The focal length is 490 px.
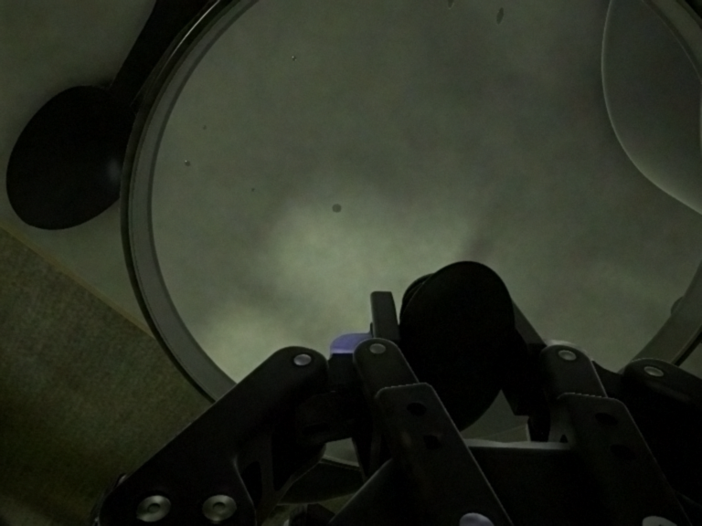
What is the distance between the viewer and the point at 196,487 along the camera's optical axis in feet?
0.257

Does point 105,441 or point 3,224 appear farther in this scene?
point 105,441

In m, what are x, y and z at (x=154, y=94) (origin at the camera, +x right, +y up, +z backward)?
(-0.062, 0.053, -0.155)

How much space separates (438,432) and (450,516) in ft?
0.060

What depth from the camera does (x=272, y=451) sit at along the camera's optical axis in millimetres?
118

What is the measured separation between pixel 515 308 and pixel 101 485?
4.341ft

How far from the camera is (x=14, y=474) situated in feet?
3.818

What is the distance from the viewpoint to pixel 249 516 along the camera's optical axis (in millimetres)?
74

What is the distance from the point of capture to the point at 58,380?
101.5 centimetres

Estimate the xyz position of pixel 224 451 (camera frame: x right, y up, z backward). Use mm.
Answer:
(-22, -33, -86)

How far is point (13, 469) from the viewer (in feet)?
3.791

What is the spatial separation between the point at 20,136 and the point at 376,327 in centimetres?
26.9

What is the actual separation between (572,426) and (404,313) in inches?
2.19

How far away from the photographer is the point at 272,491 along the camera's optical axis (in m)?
0.104

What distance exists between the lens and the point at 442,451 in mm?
82

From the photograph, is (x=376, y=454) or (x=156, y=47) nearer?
(x=376, y=454)

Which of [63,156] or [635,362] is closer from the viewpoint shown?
[635,362]
